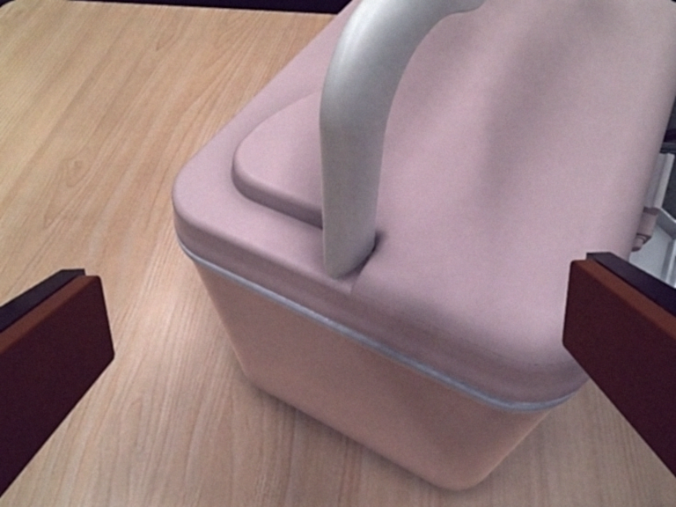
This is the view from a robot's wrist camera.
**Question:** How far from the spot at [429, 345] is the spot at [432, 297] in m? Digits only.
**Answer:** 0.016

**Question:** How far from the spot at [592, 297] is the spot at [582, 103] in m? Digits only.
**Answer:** 0.143

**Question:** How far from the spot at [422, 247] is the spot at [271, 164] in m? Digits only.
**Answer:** 0.061

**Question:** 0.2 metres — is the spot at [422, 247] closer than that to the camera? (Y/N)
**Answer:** Y

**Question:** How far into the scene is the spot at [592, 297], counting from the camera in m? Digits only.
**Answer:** 0.075

